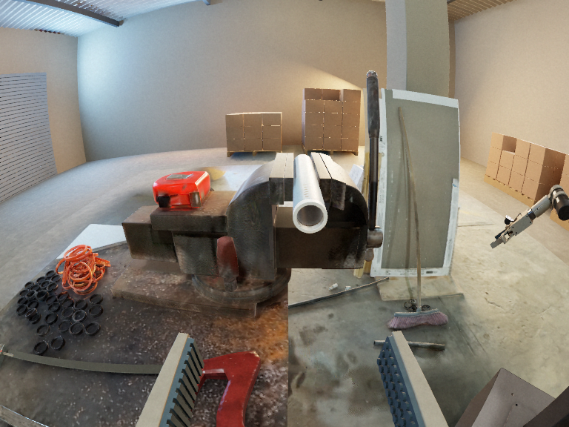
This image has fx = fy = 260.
[INFO] viewer distance to the white pipe @ 323,221 (centimeters): 19.7
[INFO] lens-to-broom @ 424,317 distance (centimeters): 116.6
[INFO] the long grey pipe @ 320,298 observed depth (centimeters): 142.4
[INFO] farther one between the red tape measure @ 164,191 and point 442,173: point 442,173
[INFO] depth at the bench vise @ 243,257 (centimeters): 32.9
